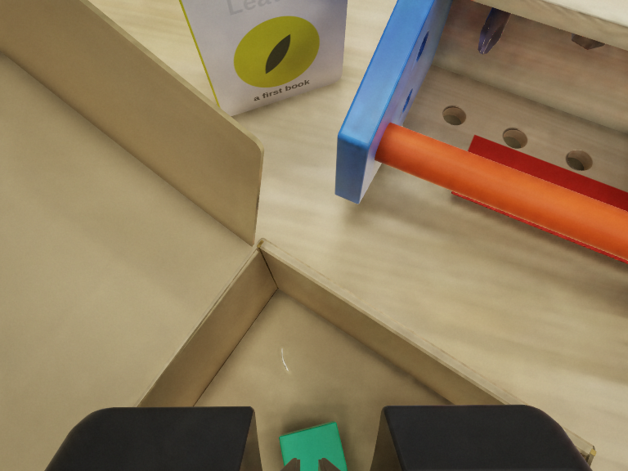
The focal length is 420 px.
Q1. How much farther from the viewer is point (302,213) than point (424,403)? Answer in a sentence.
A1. That's about 0.043 meters.

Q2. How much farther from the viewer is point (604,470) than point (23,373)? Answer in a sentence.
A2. That's about 0.058 meters.

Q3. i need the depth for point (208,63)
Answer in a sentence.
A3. The camera is 0.240 meters from point (208,63).

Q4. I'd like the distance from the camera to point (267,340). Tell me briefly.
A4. About 0.233 meters.

